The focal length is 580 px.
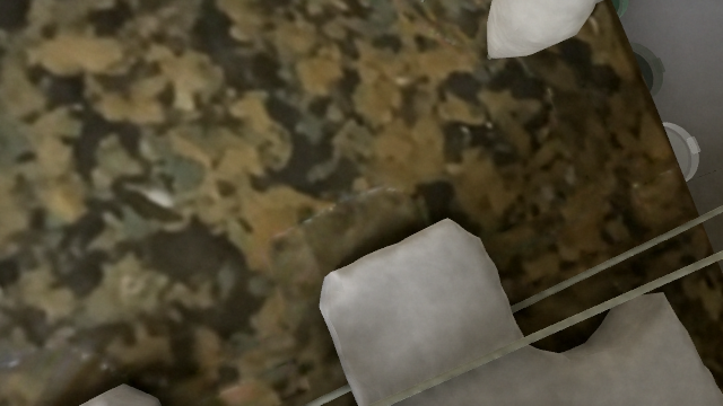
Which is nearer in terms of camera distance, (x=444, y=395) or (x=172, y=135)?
(x=444, y=395)

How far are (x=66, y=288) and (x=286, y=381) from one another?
0.181ft

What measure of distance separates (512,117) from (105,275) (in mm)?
113

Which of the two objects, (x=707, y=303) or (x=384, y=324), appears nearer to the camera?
(x=384, y=324)

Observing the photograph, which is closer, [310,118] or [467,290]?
[467,290]

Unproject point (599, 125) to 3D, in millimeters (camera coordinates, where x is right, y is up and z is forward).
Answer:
(68, 22, 166)

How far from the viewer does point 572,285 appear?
0.155m

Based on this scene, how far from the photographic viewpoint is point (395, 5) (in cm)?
16.3

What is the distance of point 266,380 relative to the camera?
13.7 centimetres

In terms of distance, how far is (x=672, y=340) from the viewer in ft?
0.444

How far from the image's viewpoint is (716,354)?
15.9cm

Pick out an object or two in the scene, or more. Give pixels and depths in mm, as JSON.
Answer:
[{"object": "thin rod", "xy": [562, 285], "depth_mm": 153}]

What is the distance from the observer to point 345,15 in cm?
15.9

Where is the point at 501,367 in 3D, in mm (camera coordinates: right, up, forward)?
(31, -36, 127)

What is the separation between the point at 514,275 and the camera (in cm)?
15.3

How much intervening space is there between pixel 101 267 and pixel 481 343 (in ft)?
0.293

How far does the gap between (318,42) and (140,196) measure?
0.201 feet

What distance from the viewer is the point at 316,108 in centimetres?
15.2
